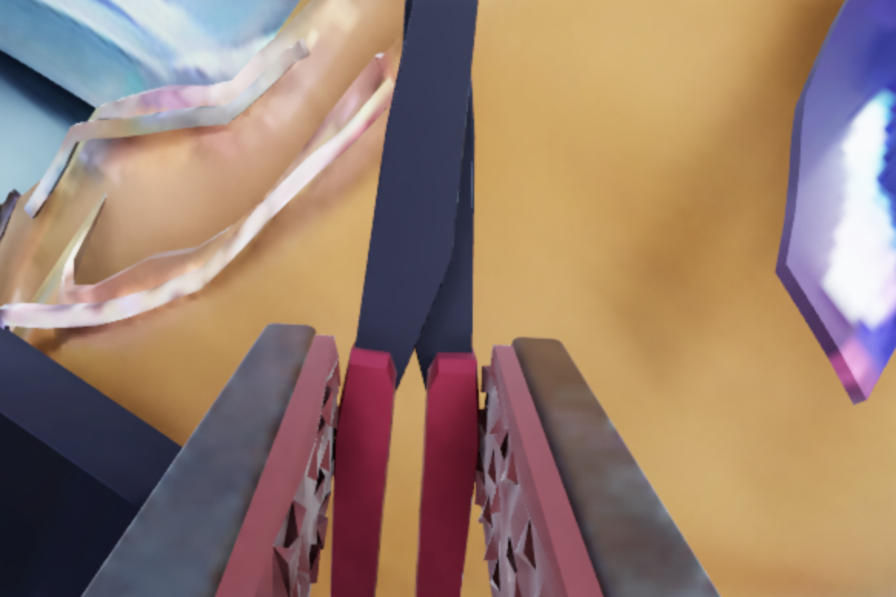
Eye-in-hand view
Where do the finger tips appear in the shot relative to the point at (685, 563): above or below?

above

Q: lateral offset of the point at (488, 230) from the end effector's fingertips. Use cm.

right: 1.6

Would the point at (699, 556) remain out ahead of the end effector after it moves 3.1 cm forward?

yep

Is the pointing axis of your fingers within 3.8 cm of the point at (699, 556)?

nope

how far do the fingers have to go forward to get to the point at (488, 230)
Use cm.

6.9

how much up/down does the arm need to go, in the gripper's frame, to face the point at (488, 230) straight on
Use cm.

up: 0.5

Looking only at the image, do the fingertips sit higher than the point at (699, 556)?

yep

